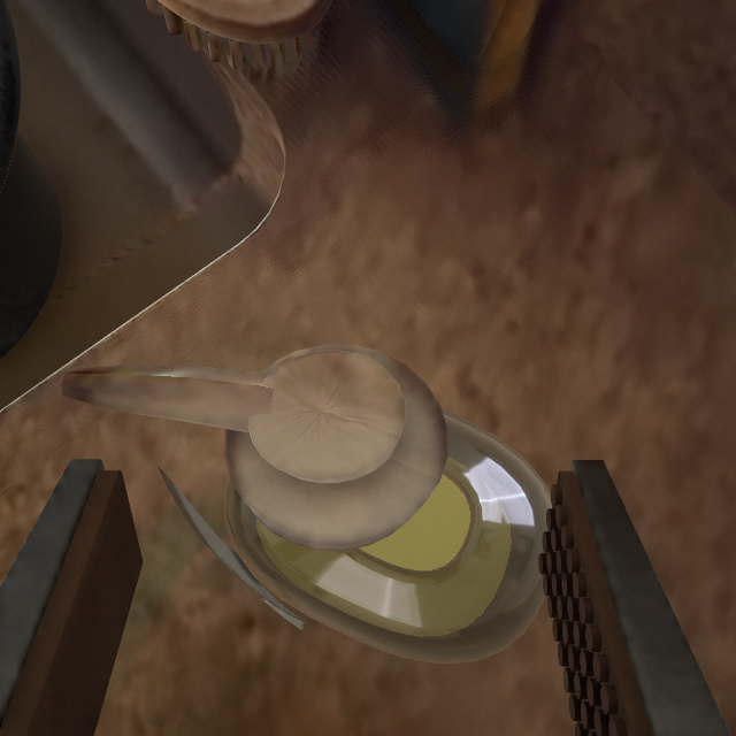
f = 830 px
<question>Find: distance between gripper tips and pixel (169, 258).</question>
<answer>0.282 m</answer>
<question>remaining end effector advance to pixel (208, 159)?</question>
<answer>0.285 m</answer>
<question>How far forward of the tool tip is pixel (173, 243), along the tool axis?</question>
<answer>0.256 m</answer>
